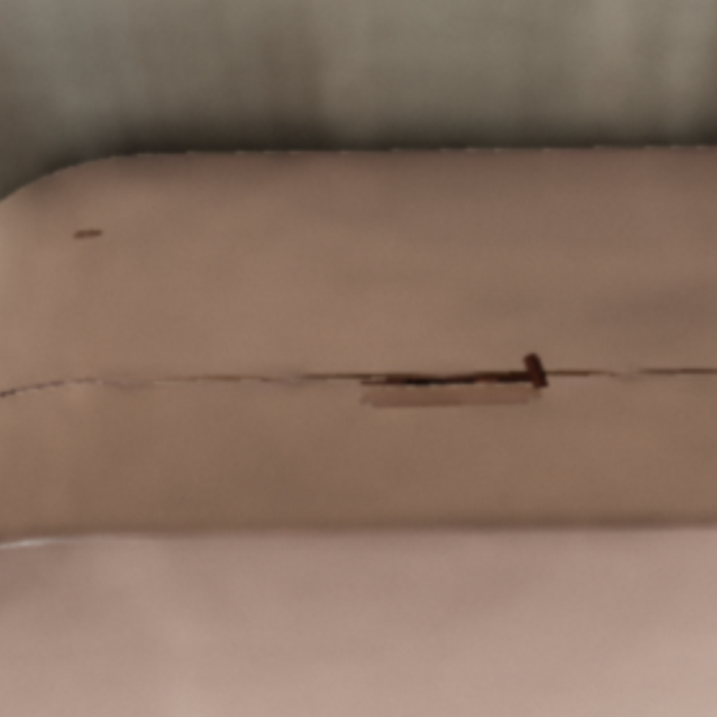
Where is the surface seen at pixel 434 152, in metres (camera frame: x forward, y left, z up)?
(0.115, -0.006, 0.015)

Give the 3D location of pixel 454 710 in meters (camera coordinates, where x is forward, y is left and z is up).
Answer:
(0.120, -0.007, -0.027)

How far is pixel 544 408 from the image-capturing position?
0.330ft

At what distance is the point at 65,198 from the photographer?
0.380ft

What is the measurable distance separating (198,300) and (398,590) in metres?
0.024

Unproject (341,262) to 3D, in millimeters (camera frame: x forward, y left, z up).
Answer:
(109, 1, 7)

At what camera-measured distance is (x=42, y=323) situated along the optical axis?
0.109m

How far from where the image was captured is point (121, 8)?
10.6 centimetres

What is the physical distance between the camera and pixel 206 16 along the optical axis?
0.106 meters

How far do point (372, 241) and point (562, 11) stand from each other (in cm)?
2.1

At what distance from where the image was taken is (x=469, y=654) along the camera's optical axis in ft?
0.363

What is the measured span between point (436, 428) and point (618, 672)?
0.026m

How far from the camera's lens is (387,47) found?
0.108m

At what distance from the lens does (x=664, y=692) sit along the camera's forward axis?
0.116 m

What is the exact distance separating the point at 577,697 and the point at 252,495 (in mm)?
35

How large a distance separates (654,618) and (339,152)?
4.1 cm

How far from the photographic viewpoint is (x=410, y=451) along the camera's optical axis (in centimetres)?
9.9
